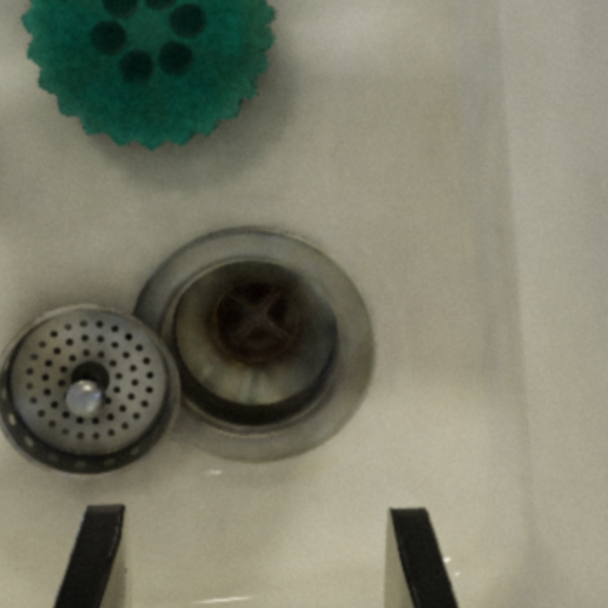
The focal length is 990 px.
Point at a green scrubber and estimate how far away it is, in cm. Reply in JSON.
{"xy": [115, 37], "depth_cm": 40.1}
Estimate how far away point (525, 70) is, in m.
0.374
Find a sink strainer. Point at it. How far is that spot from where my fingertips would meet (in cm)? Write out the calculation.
Where the fingertips would meet: pixel (255, 548), depth: about 16.9 cm
Sink strainer: pixel (73, 388), depth: about 43.0 cm
Ahead = object depth - fingertip depth = 43.0 - 16.9 = 26.1 cm
Right of the fingertips: about -8.0 cm
Down from the fingertips: about 0.5 cm
Total distance = sqrt(ahead^2 + right^2 + down^2) = sqrt(26.1^2 + (-8.0)^2 + 0.5^2) = 27.3 cm
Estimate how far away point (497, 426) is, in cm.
46.0
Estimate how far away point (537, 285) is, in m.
0.396
